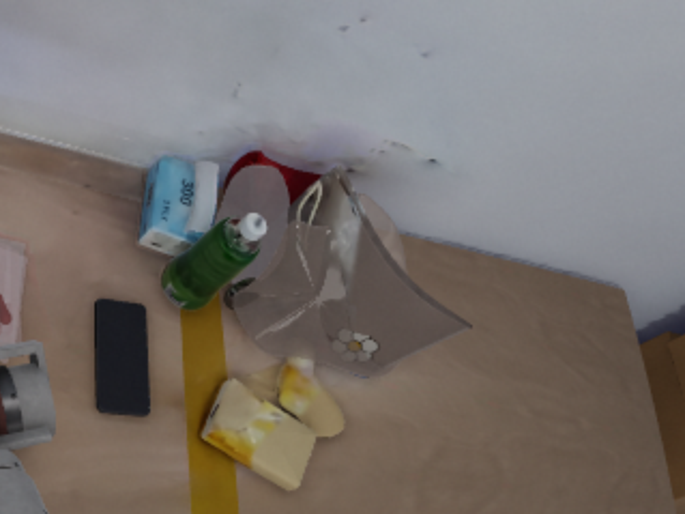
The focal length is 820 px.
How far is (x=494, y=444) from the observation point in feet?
4.291

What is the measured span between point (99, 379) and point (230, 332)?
0.698ft

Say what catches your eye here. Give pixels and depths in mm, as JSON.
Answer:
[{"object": "blue tissue box", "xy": [194, 205], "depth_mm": 1060}, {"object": "yellow packet", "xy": [267, 437], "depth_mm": 1012}, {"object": "translucent grey tote bag", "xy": [404, 327], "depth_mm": 1067}, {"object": "translucent grey plastic bag", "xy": [284, 317], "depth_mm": 1062}, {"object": "green plastic bottle", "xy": [224, 246], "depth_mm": 950}]

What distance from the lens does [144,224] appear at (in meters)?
1.049

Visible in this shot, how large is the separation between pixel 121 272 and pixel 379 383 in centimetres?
42.3

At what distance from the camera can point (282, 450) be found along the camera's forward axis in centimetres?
101.8

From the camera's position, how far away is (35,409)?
0.606 m

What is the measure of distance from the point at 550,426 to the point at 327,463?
20.10 inches

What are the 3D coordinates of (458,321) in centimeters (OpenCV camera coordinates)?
(14.9, 8.1, 103.6)

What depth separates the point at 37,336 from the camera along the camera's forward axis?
91.5 centimetres

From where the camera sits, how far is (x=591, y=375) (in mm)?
1558

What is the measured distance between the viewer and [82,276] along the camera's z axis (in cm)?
98.7

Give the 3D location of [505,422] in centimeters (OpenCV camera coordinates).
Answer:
(27.9, 27.6, 134.6)

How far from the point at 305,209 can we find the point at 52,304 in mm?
348

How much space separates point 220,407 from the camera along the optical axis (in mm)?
998
